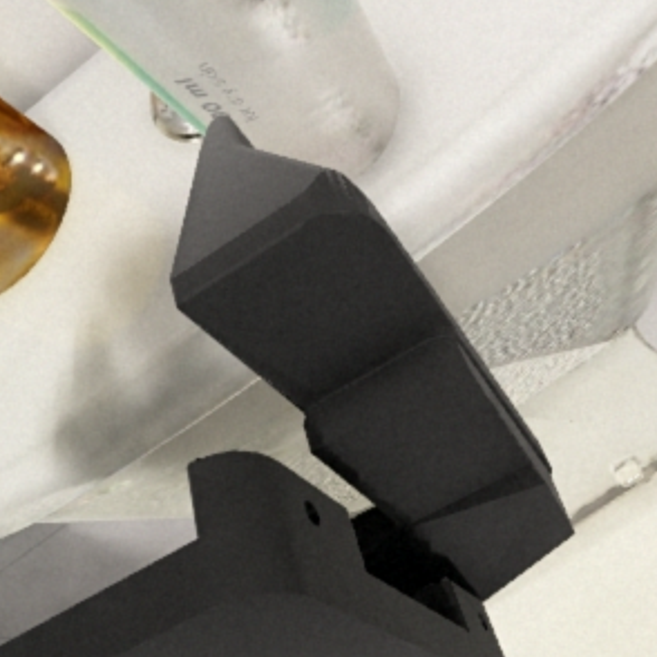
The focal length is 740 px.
- Which is the closer of the two, the surface at [343, 649] or the surface at [638, 568]?
= surface at [343, 649]
- What depth does the camera see the surface at [521, 204] at in centimeters? Number only.
= 31.2
- If I'm looking through this camera, how far away is the surface at [251, 649] in centimeters? Number only.
= 5.9
- Would you say the surface at [267, 213] lies more than 3 cm from where the camera is? Return a boolean.
= true
- quick q: the surface at [260, 110] under 30 cm from the cam? Return a boolean.
= true
- What distance separates the surface at [374, 126] from the camera in centimeters? Number only.
= 23.8
